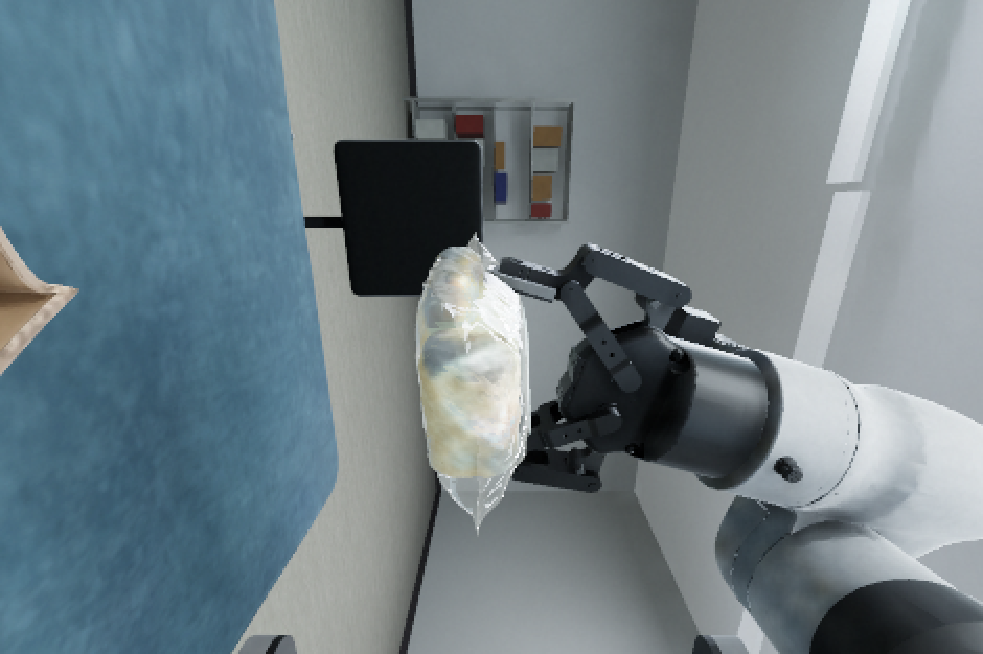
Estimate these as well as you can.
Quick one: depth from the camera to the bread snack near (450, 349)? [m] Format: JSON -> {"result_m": 0.17}
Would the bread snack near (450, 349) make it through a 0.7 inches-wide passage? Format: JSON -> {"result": false}
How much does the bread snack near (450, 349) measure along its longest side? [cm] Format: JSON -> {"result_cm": 15}
